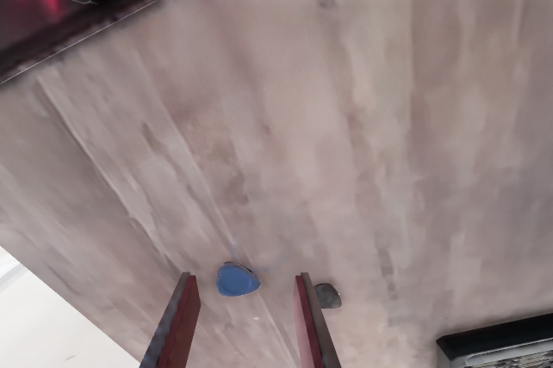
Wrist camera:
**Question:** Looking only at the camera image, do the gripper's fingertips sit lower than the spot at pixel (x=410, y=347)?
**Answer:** No

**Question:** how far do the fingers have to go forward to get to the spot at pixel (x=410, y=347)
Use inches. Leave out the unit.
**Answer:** 1.0

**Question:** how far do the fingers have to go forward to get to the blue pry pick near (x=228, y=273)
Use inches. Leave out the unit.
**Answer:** 0.9

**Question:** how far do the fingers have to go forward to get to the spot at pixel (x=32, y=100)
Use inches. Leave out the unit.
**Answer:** 0.9

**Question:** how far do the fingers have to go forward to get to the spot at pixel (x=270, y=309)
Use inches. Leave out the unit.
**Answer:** 1.0

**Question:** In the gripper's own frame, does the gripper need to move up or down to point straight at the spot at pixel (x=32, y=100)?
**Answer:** up

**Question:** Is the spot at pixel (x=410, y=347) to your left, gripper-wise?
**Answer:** No

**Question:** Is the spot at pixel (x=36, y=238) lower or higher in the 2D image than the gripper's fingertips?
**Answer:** Higher

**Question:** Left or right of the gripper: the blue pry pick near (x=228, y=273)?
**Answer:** left

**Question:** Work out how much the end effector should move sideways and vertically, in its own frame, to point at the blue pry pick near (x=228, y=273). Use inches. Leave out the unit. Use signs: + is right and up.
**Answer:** [-0.5, -0.6]

